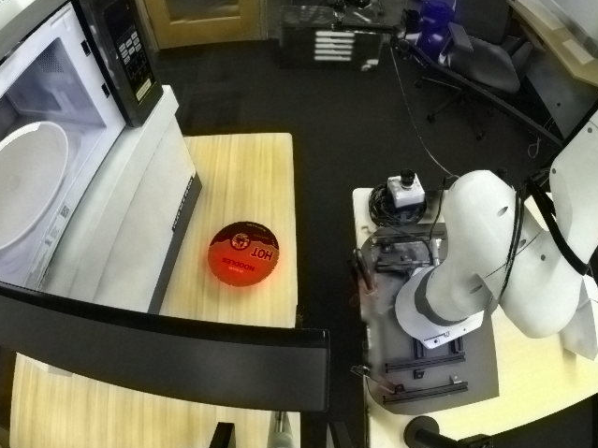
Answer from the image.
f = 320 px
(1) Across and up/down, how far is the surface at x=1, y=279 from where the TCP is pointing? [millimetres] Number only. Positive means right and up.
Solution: (-381, 45)
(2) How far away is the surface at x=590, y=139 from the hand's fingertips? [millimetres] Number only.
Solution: 389
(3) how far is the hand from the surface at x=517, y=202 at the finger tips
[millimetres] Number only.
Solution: 372
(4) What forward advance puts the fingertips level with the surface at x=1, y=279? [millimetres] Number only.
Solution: 185
